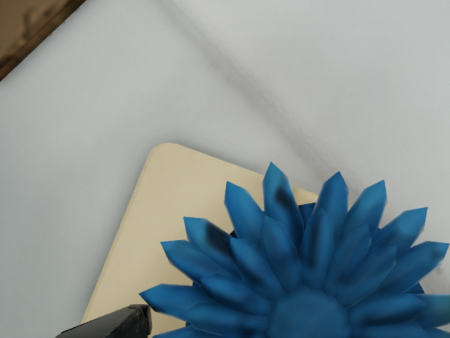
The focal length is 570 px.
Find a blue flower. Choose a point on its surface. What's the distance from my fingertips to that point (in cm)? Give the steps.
Where the fingertips would meet: pixel (310, 315), depth ~ 10.5 cm
Blue flower: pixel (374, 270), depth ~ 9.8 cm
Forward = object depth - fingertip depth = 9.8 - 10.5 = -0.7 cm
Right of the fingertips ~ 1.1 cm
Down from the fingertips ~ -1.0 cm
Total distance = sqrt(forward**2 + right**2 + down**2) = sqrt((-0.7)**2 + 1.1**2 + (-1.0)**2) = 1.6 cm
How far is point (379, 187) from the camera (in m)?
0.10
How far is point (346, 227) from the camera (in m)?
0.10
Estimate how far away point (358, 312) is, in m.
0.10
